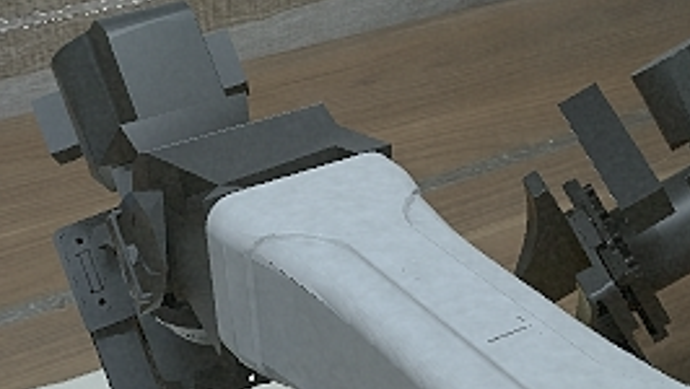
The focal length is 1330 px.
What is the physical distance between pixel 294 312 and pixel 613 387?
106 mm

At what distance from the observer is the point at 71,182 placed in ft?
3.734

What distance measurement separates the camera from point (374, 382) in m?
0.345

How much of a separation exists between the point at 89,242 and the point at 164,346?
0.063 meters

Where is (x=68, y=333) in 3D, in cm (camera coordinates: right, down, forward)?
(-20.3, 10.2, 98.0)

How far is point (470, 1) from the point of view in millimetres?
1433

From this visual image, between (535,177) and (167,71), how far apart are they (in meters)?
0.367

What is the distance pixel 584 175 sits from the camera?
1169mm

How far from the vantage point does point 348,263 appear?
363mm

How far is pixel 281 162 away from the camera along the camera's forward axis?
0.423 m

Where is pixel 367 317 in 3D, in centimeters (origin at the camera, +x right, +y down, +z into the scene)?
(0.6, 3.2, 34.3)

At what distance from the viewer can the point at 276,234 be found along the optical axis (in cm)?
37.8

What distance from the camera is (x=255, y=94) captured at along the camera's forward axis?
4.152 feet

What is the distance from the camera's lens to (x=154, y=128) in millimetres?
478

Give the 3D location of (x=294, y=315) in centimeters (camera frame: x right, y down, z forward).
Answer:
(-1.4, 3.4, 37.6)
